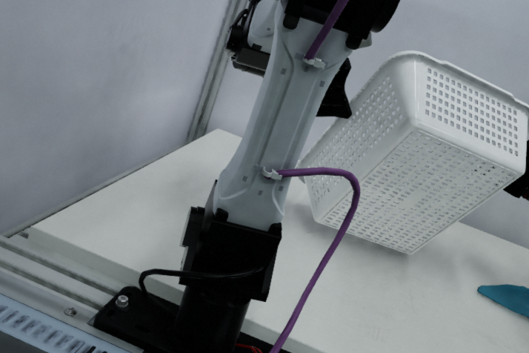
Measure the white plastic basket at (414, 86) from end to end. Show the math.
Actual span ≈ 31.9 cm
Edge pixels: (353, 234), (485, 80)
Span in the image = √((485 - 353)² + (234 - 80)²) = 203 px
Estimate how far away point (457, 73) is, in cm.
76.6
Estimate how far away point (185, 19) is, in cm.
103.4
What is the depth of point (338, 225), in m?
0.870
